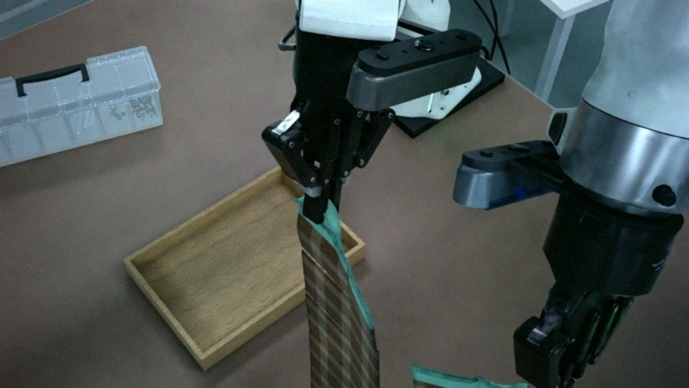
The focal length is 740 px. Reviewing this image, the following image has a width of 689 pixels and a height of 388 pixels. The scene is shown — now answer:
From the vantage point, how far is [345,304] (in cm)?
72.3

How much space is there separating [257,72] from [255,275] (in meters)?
0.496

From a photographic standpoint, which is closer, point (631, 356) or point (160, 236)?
point (631, 356)

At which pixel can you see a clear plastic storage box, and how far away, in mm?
(107,98), 1330 mm

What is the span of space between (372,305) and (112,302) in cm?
42.1

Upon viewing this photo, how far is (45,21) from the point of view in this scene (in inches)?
63.86

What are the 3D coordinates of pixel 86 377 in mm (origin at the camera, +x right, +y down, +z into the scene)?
(-390, 277, 1116)

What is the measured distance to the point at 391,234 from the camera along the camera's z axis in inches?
50.78

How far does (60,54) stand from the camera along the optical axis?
1557mm

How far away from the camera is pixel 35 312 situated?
3.879ft

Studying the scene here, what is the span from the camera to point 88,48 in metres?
1.571

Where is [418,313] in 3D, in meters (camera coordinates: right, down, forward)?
(0.120, 0.193, 1.195)

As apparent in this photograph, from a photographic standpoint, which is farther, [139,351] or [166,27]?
[166,27]

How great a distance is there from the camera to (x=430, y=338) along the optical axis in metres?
1.168

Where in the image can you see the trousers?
(356, 344)

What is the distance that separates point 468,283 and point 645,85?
846mm

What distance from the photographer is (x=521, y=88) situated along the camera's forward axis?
1.523 metres

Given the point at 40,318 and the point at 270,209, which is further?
the point at 270,209

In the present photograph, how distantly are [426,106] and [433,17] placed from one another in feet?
0.652
